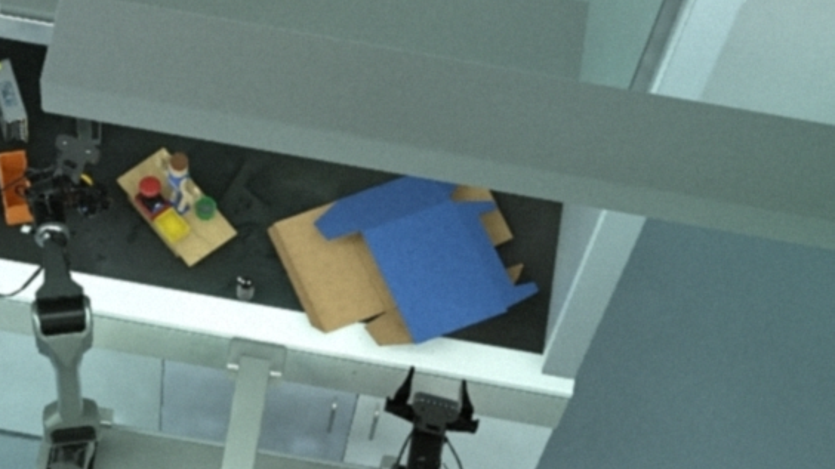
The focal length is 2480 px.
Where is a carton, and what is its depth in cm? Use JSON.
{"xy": [348, 255], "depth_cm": 446.1}
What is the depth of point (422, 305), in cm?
435.3
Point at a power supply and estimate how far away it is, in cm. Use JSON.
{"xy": [0, 82], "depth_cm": 446.4}
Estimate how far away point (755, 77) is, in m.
4.964
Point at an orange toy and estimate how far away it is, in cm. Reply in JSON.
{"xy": [11, 162], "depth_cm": 446.8}
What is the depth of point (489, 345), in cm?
440.5
